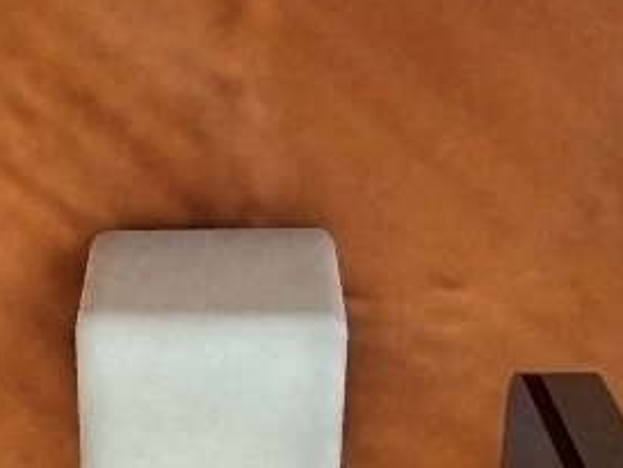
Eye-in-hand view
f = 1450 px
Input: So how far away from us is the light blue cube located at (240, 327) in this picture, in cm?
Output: 12.9
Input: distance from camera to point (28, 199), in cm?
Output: 14.8
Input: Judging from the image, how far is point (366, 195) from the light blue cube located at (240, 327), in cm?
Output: 2.6
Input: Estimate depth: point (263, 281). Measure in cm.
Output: 13.6
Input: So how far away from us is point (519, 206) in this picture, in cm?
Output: 15.1
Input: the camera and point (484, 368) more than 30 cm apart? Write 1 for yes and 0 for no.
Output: 0
